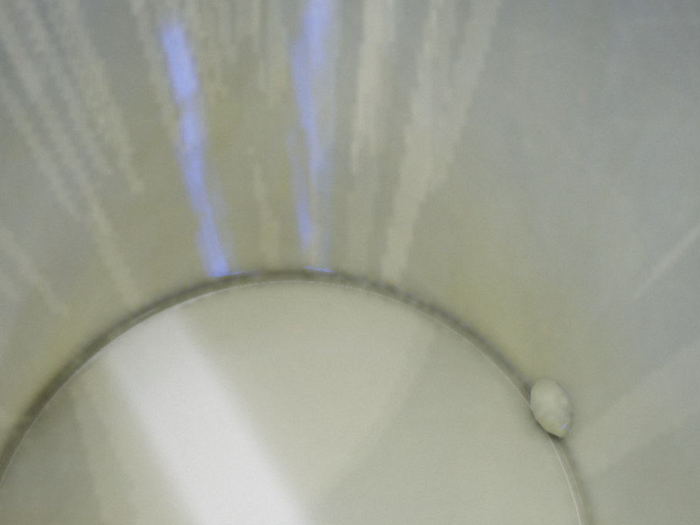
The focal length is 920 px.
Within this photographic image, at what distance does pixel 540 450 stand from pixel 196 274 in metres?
0.05

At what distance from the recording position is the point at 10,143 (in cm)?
8.8

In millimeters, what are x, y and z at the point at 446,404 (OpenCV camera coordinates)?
(12, 18, 116)

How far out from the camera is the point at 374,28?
0.09 metres

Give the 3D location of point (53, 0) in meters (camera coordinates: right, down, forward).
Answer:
(-0.026, -0.023, 0.079)

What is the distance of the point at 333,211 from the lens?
11.1 centimetres

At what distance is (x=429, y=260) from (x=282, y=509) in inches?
1.37

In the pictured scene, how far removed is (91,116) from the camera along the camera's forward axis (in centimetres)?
9.1

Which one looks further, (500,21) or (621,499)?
(621,499)

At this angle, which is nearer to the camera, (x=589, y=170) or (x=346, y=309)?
(x=589, y=170)

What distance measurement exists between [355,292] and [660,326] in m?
0.04

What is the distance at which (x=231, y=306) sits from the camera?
0.397 ft

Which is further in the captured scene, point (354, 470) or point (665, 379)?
point (354, 470)

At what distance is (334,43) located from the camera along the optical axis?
0.289 ft

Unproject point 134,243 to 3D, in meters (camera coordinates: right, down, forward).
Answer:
(-0.026, -0.002, 0.109)

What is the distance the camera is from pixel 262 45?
0.292 ft

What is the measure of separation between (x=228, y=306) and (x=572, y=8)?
63 millimetres

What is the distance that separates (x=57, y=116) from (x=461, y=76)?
0.129 feet

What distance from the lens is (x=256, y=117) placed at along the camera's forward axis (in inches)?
3.84

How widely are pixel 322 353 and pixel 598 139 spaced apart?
0.164ft

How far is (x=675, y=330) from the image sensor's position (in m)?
0.09
